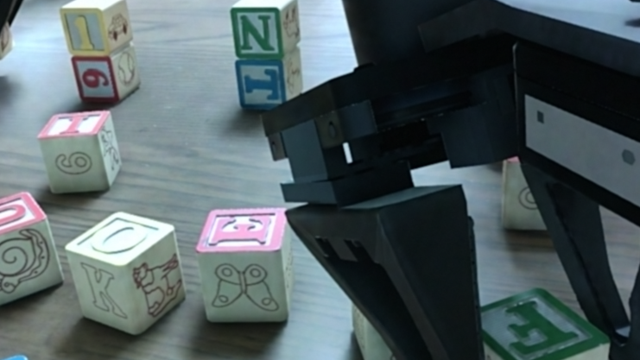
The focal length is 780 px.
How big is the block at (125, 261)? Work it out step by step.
Real size ≈ 4.7 cm
Edges: (112, 214), (144, 330)
Size in pixels = √((144 − 112)² + (330 − 214)²) = 120 px
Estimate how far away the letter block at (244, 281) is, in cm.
29.2
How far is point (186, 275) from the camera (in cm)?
31.2
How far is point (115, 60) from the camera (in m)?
0.486
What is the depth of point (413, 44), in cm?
18.2
